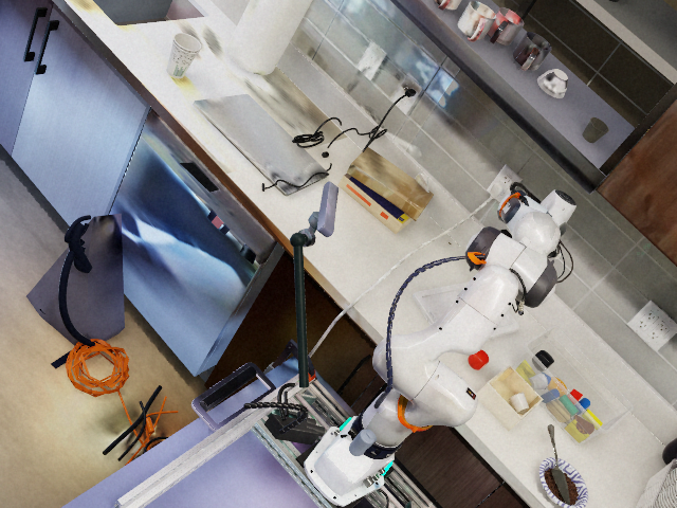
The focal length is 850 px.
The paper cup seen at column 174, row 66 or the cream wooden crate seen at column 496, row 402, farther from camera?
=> paper cup
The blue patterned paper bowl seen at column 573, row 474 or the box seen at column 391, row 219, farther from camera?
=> box
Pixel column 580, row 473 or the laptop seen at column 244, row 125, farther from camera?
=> laptop seen at column 244, row 125
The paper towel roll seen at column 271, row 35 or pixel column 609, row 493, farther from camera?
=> paper towel roll seen at column 271, row 35
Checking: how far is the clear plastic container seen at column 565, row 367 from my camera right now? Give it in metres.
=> 2.56
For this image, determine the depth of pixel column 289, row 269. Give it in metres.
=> 2.51
